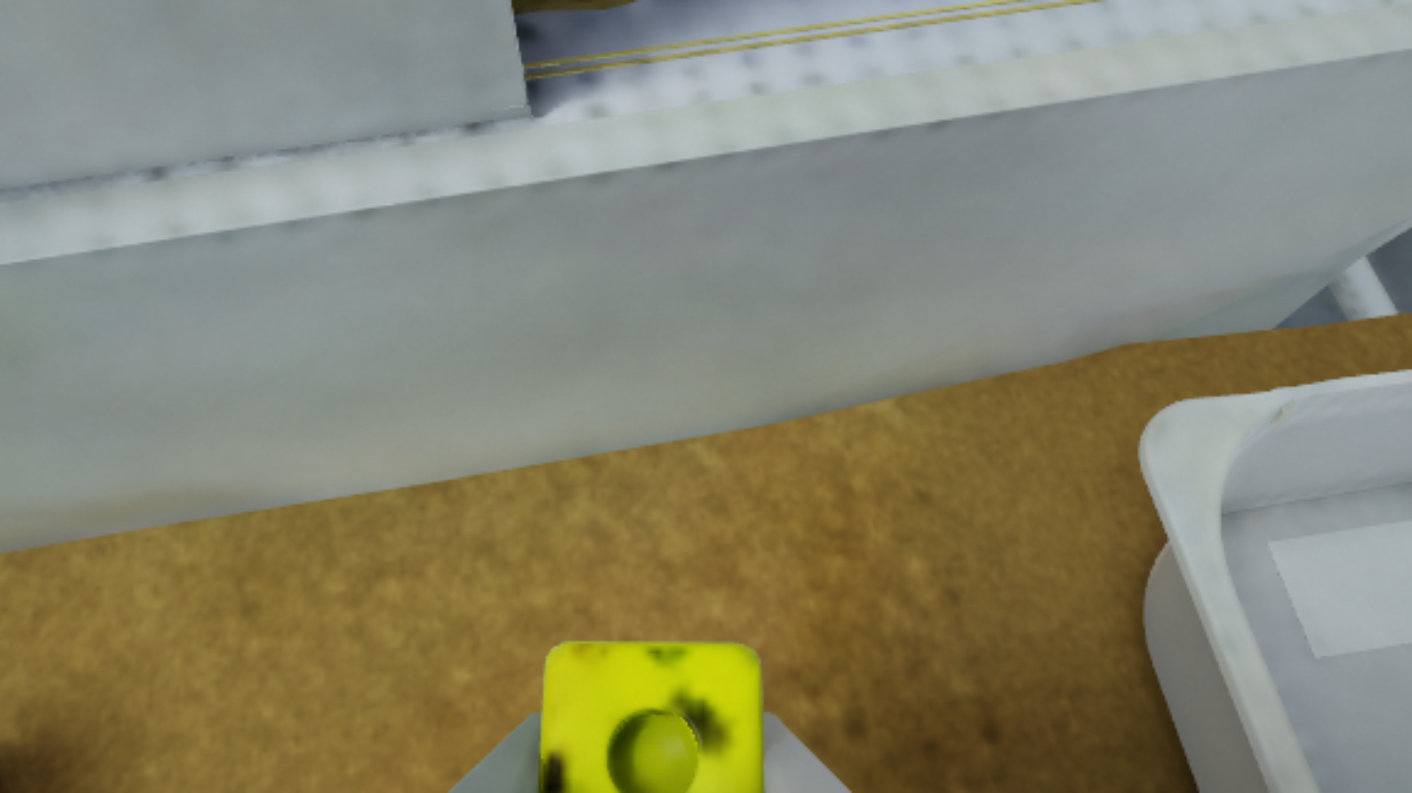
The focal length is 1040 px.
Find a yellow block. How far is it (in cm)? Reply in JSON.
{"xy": [657, 769], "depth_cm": 17.1}
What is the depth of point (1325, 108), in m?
0.324
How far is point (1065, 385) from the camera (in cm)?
50.6
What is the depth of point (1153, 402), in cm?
50.2
